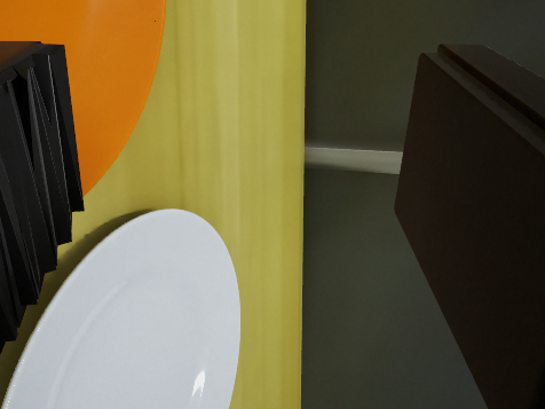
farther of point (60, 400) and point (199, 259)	point (199, 259)
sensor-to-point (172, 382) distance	22.9 centimetres
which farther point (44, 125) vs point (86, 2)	point (86, 2)
